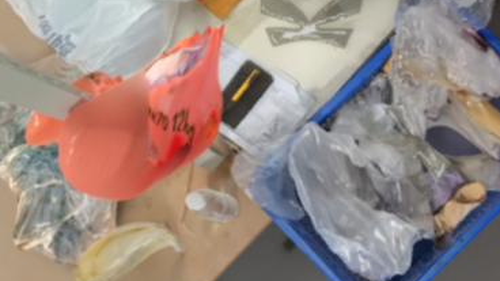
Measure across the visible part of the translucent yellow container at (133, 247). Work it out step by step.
Actual size ≈ 20.9 cm
Edge pixels: (72, 273), (169, 230)
Size in pixels = √((169 - 72)² + (273 - 230)²) = 106 px
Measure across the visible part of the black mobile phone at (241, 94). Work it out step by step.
Actual size ≈ 7.9 cm
Edge pixels: (227, 84), (255, 104)
Size in pixels = √((255 - 227)² + (104 - 84)²) = 34 px
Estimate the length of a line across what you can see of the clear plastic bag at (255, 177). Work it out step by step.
Actual size ≈ 11.5 cm
Edge pixels: (235, 179), (290, 175)
Size in pixels = √((290 - 235)² + (179 - 175)²) = 55 px
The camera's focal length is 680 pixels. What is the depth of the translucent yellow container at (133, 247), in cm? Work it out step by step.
Depth = focal length · actual size / size in pixels = 680 · 20.9 / 106 = 134.1 cm
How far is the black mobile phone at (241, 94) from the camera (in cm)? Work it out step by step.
Depth = focal length · actual size / size in pixels = 680 · 7.9 / 34 = 158.0 cm
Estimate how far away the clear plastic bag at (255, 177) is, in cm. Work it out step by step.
Depth = focal length · actual size / size in pixels = 680 · 11.5 / 55 = 142.2 cm
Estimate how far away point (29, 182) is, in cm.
138.5
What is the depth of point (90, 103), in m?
0.85
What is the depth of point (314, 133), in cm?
140.4
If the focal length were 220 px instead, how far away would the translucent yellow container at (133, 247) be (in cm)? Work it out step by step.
Depth = focal length · actual size / size in pixels = 220 · 20.9 / 106 = 43.4 cm
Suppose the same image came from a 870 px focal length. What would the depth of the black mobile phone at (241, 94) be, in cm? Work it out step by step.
Depth = focal length · actual size / size in pixels = 870 · 7.9 / 34 = 202.1 cm
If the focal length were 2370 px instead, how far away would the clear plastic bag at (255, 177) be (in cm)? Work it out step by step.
Depth = focal length · actual size / size in pixels = 2370 · 11.5 / 55 = 495.5 cm
